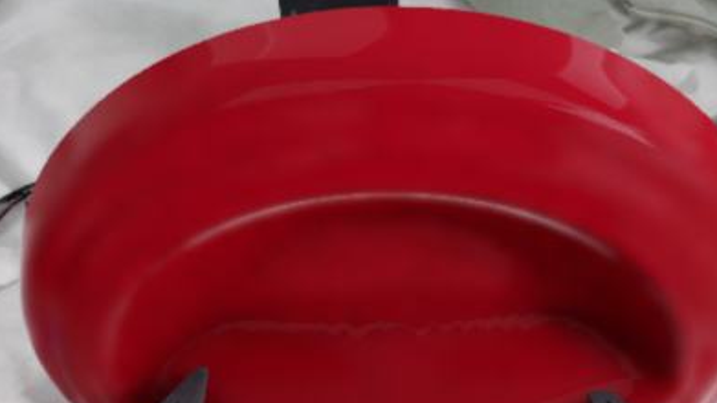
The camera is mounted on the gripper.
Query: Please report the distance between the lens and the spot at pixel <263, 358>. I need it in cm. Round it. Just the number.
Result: 12
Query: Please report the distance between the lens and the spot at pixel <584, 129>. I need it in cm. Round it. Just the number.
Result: 8
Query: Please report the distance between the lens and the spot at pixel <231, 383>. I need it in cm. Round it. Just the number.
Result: 12
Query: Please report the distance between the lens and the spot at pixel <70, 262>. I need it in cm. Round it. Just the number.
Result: 10
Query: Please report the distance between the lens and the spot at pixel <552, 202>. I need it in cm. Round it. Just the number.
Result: 8
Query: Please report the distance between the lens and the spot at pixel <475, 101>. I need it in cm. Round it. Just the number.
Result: 8
